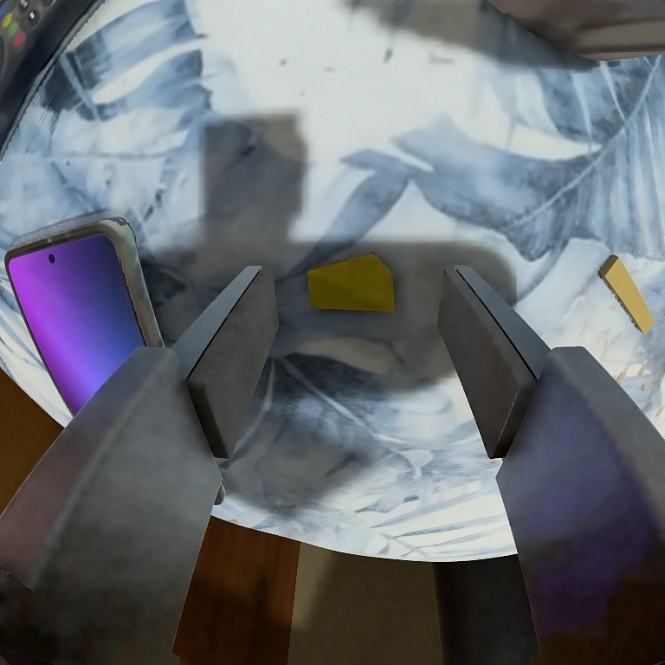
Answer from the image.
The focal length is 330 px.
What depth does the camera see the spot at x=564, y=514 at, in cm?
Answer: 3.0 centimetres
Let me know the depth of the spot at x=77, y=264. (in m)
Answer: 0.092 metres
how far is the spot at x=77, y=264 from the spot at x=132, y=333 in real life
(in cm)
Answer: 3.3 centimetres
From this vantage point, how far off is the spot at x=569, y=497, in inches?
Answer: 1.2 inches
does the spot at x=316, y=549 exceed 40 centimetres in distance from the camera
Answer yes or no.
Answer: Yes
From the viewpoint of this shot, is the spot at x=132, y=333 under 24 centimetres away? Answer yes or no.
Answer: Yes
